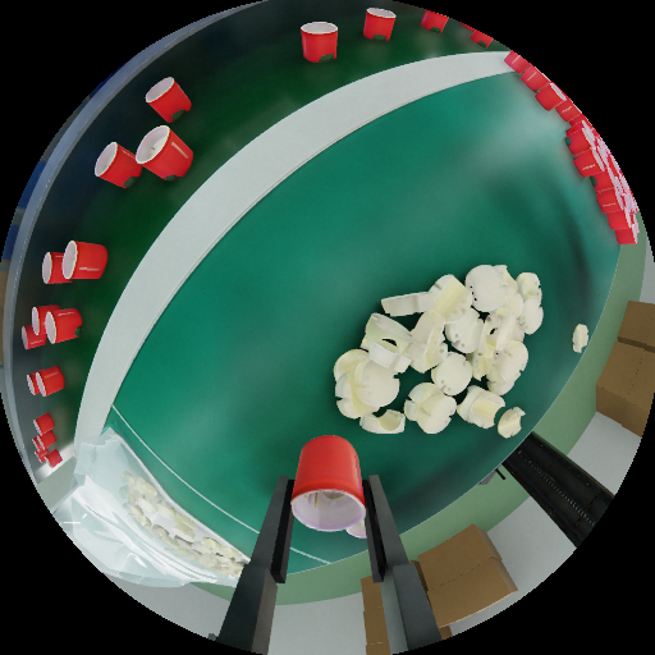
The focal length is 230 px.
Does the clear plastic bag at pixel (101, 453) or the red case at pixel (320, 467) sit farther from the camera? Answer: The clear plastic bag
Let me know the depth of the belt rail at pixel (134, 319). (in centimetres) A rough figure will do. Answer: 13 centimeters
Tell me the distance from the viewpoint to the loose white insert at pixel (532, 303). (in centimetres) A rough figure will do. Answer: 12 centimeters
How far are the loose white insert at pixel (532, 303) and the red case at pixel (320, 467) from each other, in centimetres? A rough figure will do. Answer: 17 centimeters
Check whether the distance from the camera to point (416, 257) is below 30 centimeters. Answer: Yes
Please tell me the depth of point (237, 265) as seen from the camera. (in centimetres) A rough figure will do. Answer: 12 centimeters
is the camera less than 5.6 centimeters away from point (178, 256) Answer: No
For this image, determine the depth of point (433, 184). (in centimetres) A rough figure will do. Answer: 12 centimeters
